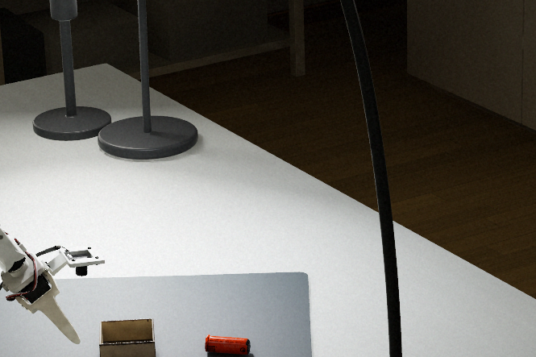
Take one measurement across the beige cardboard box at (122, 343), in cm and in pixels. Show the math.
Real span ≈ 6.4 cm
Endpoints: (99, 345), (154, 342)
Span in pixels = sqrt((154 - 99)^2 + (345 - 342)^2) = 55 px
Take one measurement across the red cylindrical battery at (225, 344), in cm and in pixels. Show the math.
Real span ≈ 5.4 cm
Endpoints: (205, 343), (250, 347)
Span in pixels = sqrt((250 - 205)^2 + (347 - 343)^2) = 45 px
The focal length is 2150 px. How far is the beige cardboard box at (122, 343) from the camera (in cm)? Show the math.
Depth = focal length * real span / span in pixels = 2150 * 6.4 / 55 = 250.2 cm
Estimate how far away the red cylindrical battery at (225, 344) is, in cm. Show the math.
Depth = focal length * real span / span in pixels = 2150 * 5.4 / 45 = 258.0 cm
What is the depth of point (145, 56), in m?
3.157
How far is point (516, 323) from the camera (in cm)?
261.0
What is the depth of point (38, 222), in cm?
294.2
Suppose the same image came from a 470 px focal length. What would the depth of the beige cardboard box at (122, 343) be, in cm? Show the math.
Depth = focal length * real span / span in pixels = 470 * 6.4 / 55 = 54.7 cm
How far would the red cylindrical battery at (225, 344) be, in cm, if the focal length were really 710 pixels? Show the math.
Depth = focal length * real span / span in pixels = 710 * 5.4 / 45 = 85.2 cm
